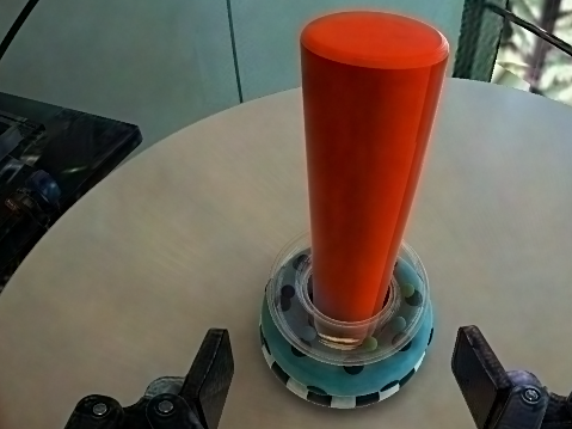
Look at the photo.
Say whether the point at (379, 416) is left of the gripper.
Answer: no
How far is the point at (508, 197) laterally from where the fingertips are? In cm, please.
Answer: 17 right
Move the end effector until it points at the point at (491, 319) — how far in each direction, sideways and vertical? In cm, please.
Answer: 11 right; 6 down
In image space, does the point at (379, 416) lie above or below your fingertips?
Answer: below
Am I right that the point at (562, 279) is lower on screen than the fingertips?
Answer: no
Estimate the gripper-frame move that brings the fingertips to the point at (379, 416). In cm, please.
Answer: 3 right; 9 down; 3 forward
